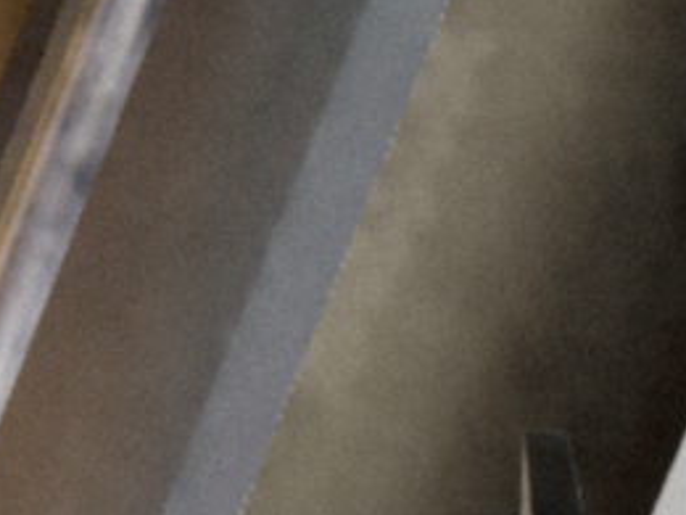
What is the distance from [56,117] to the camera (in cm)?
20.7

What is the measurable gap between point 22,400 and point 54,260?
0.238 ft

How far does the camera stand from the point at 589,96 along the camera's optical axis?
1.336 ft

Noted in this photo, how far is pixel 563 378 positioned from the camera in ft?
1.473

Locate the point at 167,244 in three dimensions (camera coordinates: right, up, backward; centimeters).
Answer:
(-3.9, 0.3, -23.5)

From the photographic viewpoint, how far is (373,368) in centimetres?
38.4

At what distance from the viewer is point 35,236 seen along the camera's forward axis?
209 millimetres

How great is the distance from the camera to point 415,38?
0.209 meters

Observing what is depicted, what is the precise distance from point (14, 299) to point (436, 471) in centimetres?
24.8

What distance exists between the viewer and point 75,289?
264 millimetres

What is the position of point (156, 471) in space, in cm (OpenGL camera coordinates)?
(-3.7, -4.4, -21.3)

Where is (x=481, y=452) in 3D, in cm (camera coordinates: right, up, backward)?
(6.1, -8.5, -43.2)

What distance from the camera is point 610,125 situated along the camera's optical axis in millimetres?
419

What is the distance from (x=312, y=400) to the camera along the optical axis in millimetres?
372
